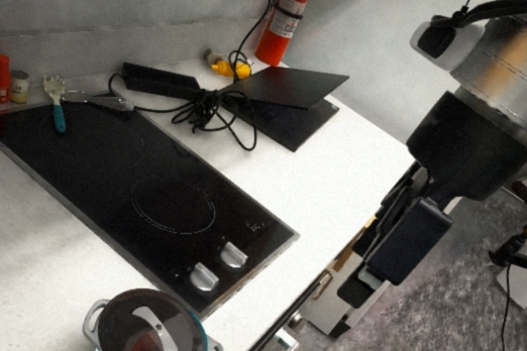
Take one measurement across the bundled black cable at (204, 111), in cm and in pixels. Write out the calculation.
Physical span ≈ 8.3 cm
Endpoints: (191, 130), (215, 96)
Span in the image = √((215 − 191)² + (130 − 96)²) = 42 px
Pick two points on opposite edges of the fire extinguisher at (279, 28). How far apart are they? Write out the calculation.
Physical span ≈ 8.3 cm
Endpoints: (265, 23), (292, 33)
Span in the image = √((292 − 265)² + (33 − 23)²) = 29 px
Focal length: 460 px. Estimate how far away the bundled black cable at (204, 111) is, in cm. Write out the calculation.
Distance from the camera = focal length × physical span / span in the image = 460 × 8.3 / 42 = 90.9 cm
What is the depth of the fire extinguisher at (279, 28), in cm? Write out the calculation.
Distance from the camera = focal length × physical span / span in the image = 460 × 8.3 / 29 = 131.7 cm
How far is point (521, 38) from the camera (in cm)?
27.6
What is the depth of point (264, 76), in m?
1.234
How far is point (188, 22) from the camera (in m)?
1.106
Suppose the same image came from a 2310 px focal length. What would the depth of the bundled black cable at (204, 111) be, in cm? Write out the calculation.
Distance from the camera = focal length × physical span / span in the image = 2310 × 8.3 / 42 = 456.5 cm
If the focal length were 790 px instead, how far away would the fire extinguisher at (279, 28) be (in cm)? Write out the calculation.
Distance from the camera = focal length × physical span / span in the image = 790 × 8.3 / 29 = 226.1 cm
